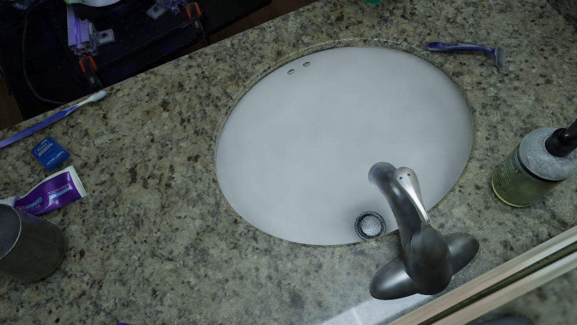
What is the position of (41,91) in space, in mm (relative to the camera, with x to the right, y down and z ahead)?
(-525, -150, 901)

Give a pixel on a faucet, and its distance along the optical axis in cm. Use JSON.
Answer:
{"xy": [404, 178], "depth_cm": 49.9}

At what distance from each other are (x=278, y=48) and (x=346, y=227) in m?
0.341

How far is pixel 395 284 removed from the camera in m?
0.551

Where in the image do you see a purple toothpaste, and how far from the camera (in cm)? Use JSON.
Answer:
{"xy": [44, 194], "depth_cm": 64.7}

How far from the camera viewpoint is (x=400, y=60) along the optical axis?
768 mm

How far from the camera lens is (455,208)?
0.605m

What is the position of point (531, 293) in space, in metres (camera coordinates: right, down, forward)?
(0.099, 0.053, 0.172)

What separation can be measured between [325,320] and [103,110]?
0.500 meters

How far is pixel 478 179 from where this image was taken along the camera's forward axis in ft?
2.035

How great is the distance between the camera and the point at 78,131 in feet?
2.335

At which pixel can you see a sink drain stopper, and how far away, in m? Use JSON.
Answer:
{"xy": [374, 229], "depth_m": 0.751}

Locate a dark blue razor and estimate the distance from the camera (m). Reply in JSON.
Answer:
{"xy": [493, 52], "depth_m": 0.689}

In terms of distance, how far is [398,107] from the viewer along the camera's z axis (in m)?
0.805

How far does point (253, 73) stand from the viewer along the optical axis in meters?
0.733

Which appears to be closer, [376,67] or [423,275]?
[423,275]

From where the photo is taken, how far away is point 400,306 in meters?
0.556

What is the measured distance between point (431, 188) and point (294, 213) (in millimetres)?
250

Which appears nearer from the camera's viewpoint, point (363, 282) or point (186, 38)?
point (363, 282)

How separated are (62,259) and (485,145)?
65.1 cm

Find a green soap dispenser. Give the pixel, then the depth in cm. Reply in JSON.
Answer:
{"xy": [538, 174], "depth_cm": 50.1}

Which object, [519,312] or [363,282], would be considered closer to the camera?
[519,312]
